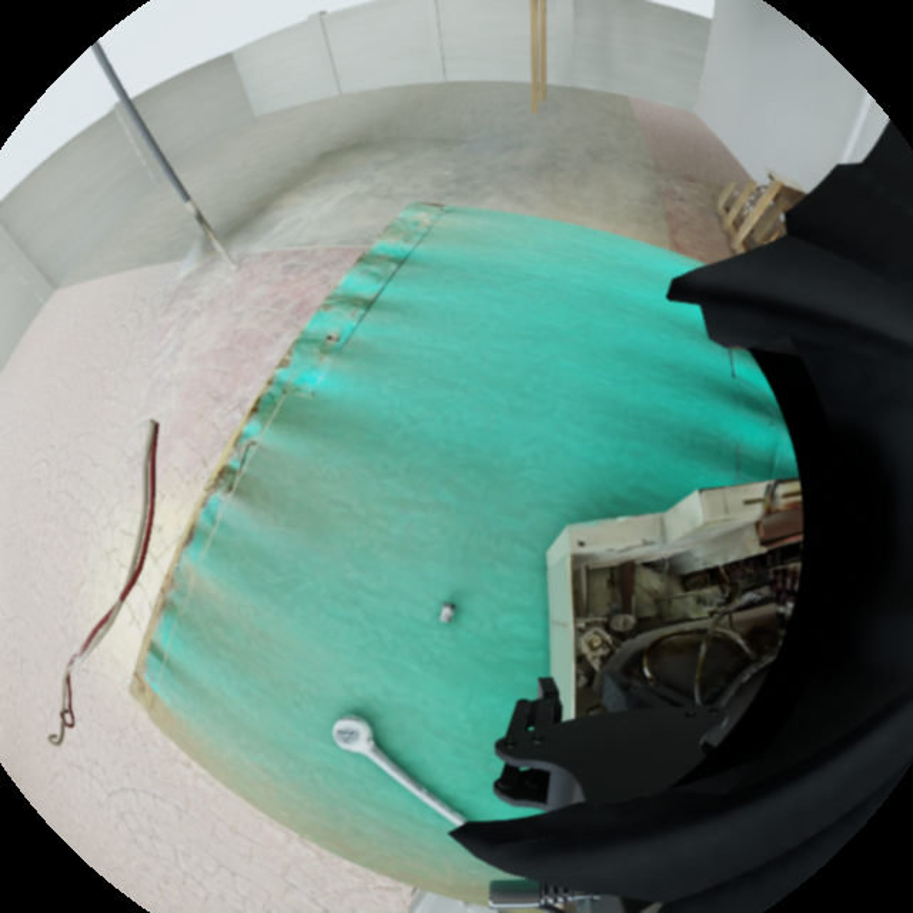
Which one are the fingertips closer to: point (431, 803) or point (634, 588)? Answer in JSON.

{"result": "point (634, 588)"}

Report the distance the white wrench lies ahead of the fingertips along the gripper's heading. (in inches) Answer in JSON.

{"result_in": 4.0}

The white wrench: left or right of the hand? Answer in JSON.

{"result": "left"}

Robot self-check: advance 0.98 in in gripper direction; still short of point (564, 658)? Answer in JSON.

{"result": true}

